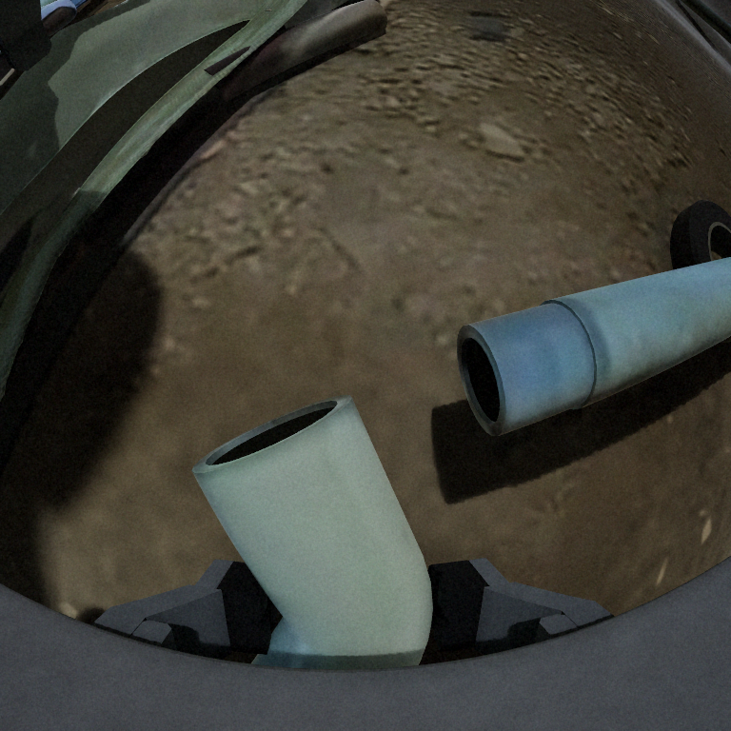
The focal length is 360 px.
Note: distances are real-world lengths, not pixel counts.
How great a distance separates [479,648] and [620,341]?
0.08 metres

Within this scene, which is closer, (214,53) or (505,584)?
(505,584)

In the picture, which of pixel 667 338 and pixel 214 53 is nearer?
pixel 667 338

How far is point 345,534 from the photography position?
2.15 inches

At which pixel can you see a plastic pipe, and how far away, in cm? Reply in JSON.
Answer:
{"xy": [574, 341], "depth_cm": 7.0}

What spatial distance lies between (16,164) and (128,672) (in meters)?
0.18

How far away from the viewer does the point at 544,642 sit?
0.03 meters

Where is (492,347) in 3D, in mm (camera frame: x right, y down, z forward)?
(26, -4, 70)

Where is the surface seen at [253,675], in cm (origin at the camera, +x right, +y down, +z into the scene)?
(-1.3, 3.5, 2.9)

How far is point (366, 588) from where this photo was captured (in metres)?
0.06

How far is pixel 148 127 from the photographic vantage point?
0.10m

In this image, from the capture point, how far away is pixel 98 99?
3.57 inches

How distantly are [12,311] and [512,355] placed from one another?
162 millimetres

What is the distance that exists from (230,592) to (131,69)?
0.19 meters

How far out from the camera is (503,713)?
0.071 ft

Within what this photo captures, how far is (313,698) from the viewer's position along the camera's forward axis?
0.084 ft

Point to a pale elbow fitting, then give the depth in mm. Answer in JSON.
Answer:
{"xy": [263, 494], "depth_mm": 52}

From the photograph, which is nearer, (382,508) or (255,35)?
(382,508)

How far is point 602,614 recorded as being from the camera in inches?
1.71
